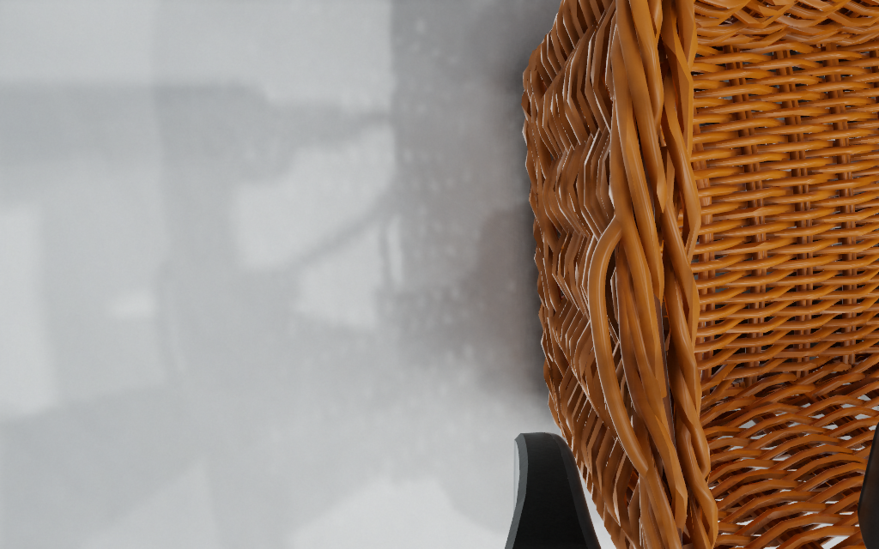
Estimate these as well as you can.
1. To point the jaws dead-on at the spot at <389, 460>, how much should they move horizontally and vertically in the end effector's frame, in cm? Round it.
5 centimeters left and 6 centimeters down
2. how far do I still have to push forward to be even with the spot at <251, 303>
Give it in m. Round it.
~0.09 meters
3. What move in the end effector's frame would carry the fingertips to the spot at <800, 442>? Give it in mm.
77 millimeters right, 65 millimeters down and 103 millimeters forward
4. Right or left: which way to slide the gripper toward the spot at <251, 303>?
left
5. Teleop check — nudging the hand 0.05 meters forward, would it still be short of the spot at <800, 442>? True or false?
true
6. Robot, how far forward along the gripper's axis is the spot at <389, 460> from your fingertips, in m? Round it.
~0.09 meters
